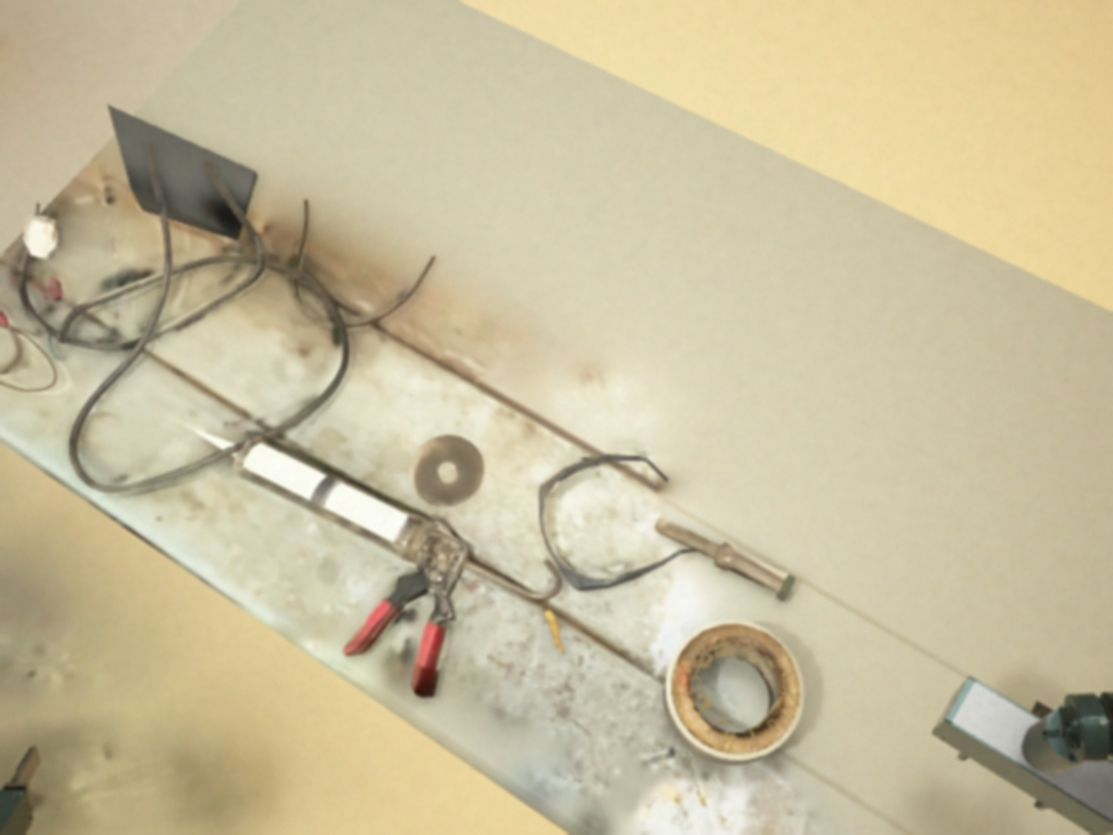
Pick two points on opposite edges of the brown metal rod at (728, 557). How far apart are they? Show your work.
Physical span ≈ 16.6 cm
Edge pixels: (657, 521), (789, 589)
Apparent span = √((789 - 657)² + (589 - 521)²) = 148 px
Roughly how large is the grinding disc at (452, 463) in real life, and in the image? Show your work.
Physical span ≈ 9.1 cm
Edge pixels: (420, 497), (472, 444)
Apparent span = √((472 - 420)² + (497 - 444)²) = 74 px
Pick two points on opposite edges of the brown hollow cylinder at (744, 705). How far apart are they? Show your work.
Physical span ≈ 14.0 cm
Edge pixels: (681, 642), (782, 742)
Apparent span = √((782 - 681)² + (742 - 642)²) = 142 px
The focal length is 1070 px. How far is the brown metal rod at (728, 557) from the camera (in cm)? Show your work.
Depth = focal length × physical span / apparent span = 1070 × 16.6 / 148 = 120.0 cm
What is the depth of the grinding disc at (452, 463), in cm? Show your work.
Depth = focal length × physical span / apparent span = 1070 × 9.1 / 74 = 131.6 cm
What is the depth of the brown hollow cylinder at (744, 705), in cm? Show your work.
Depth = focal length × physical span / apparent span = 1070 × 14.0 / 142 = 105.5 cm
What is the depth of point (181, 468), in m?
1.281
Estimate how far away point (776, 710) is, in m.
1.091
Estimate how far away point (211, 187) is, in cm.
144.6
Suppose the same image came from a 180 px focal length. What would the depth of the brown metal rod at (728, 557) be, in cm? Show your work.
Depth = focal length × physical span / apparent span = 180 × 16.6 / 148 = 20.2 cm
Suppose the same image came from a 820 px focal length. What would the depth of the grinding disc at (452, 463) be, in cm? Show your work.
Depth = focal length × physical span / apparent span = 820 × 9.1 / 74 = 100.8 cm
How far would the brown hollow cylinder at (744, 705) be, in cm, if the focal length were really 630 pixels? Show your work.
Depth = focal length × physical span / apparent span = 630 × 14.0 / 142 = 62.1 cm
